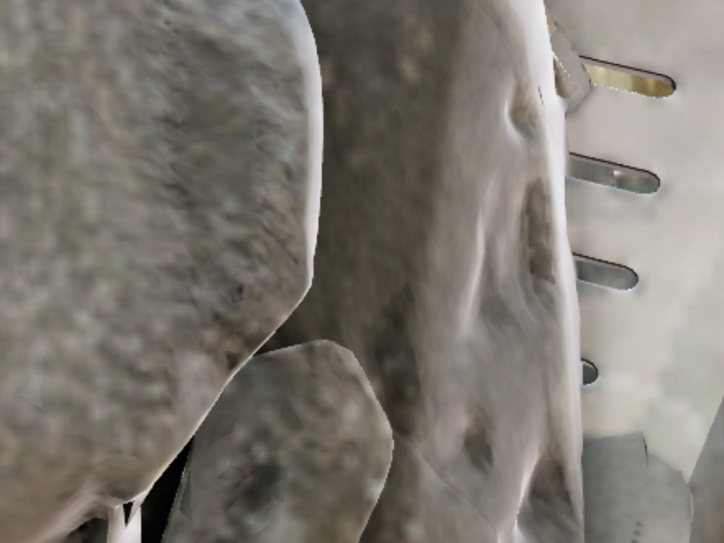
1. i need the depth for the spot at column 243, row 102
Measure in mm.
297 millimetres.
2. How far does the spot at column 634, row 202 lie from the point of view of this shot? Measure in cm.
45.7 centimetres.
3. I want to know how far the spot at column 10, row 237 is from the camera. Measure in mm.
258 millimetres.
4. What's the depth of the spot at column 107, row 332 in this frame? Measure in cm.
25.3 centimetres.
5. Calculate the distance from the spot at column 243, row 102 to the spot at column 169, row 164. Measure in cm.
1.9 centimetres.
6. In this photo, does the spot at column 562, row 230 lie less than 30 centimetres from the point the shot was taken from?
No.
